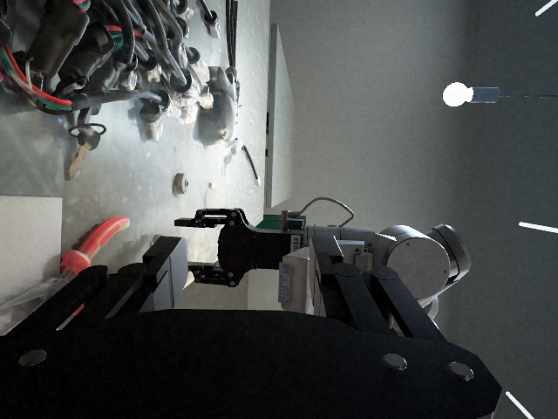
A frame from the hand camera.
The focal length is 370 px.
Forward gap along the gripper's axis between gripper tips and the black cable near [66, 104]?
125 millimeters
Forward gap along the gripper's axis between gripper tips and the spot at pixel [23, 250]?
99 millimeters
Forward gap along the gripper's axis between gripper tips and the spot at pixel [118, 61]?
209 millimeters
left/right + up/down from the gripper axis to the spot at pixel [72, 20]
left: 115 millimeters; up: 98 millimeters
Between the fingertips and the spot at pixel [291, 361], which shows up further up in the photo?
the fingertips
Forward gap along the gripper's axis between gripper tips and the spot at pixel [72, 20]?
131 millimeters
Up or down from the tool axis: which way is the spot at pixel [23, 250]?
down
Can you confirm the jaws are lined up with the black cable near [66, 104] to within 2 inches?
no
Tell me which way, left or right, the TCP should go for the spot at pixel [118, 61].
left
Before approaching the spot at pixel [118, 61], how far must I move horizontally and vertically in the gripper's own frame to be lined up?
left: 122 millimeters; up: 81 millimeters
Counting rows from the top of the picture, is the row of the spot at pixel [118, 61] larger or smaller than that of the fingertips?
smaller
